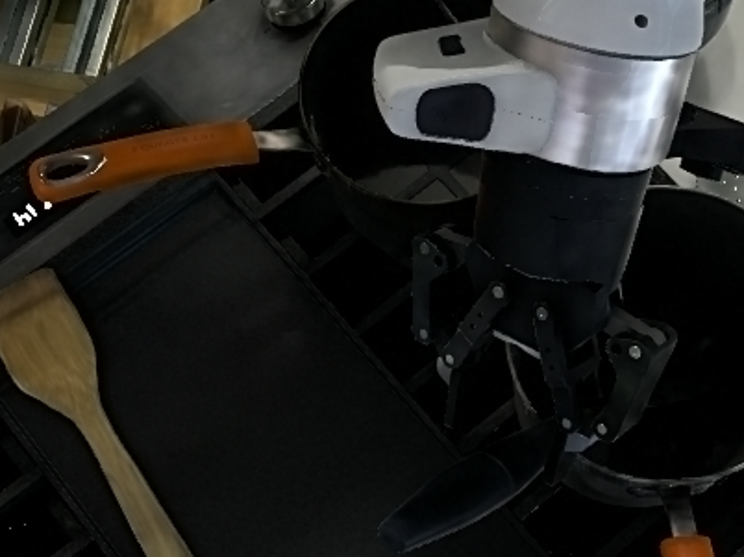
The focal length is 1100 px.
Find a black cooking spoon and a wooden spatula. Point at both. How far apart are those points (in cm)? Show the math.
Black cooking spoon: pixel (474, 480), depth ≈ 55.1 cm
Wooden spatula: pixel (45, 332), depth ≈ 79.1 cm
Gap across the image ≈ 32.0 cm
Depth gap = 79.1 − 55.1 = 24.0 cm
Total distance = √(gap across the image² + depth gap²) = √(32.0² + 24.0²) = 40.0 cm
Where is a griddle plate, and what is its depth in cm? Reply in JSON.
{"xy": [191, 334], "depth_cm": 80.0}
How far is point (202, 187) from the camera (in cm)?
83.0
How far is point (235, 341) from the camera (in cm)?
79.9
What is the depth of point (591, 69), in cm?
43.1
